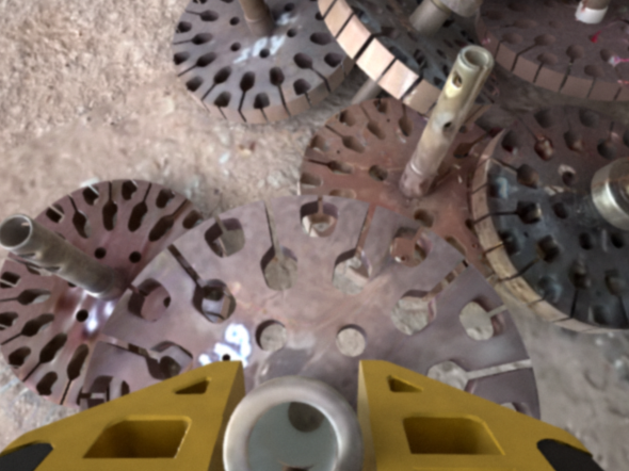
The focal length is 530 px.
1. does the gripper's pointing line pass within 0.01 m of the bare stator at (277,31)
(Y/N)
N
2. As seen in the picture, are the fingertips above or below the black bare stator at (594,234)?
In the picture, the fingertips are below the black bare stator at (594,234).
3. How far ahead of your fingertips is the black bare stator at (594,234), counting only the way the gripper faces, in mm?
Around 190 mm forward.
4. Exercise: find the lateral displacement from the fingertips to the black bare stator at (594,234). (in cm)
16.1 cm right or so.
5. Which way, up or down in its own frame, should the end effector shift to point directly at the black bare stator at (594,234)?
Move down.
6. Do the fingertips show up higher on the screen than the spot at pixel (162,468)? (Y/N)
Y.
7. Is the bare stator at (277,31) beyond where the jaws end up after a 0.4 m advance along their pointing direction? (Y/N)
N
